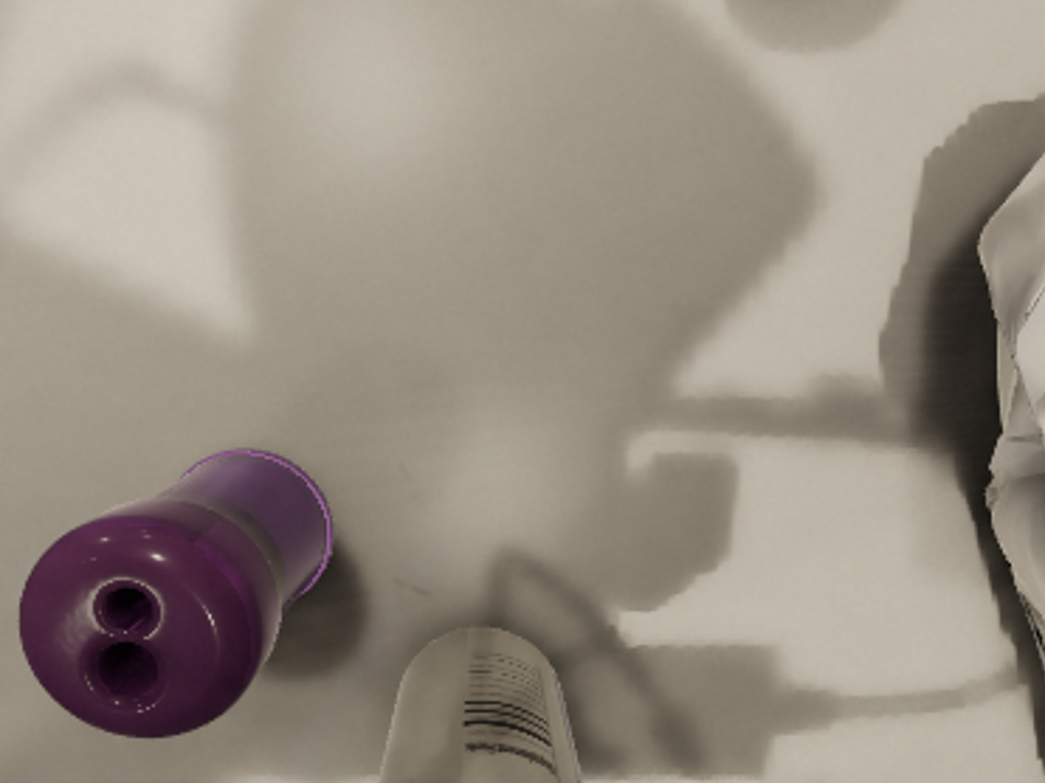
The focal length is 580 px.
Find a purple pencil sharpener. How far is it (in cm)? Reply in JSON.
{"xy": [246, 491], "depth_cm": 13.5}
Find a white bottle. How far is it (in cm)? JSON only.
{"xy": [483, 702], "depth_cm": 12.7}
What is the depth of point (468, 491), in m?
0.16
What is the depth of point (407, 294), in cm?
15.2
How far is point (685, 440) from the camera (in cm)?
15.9
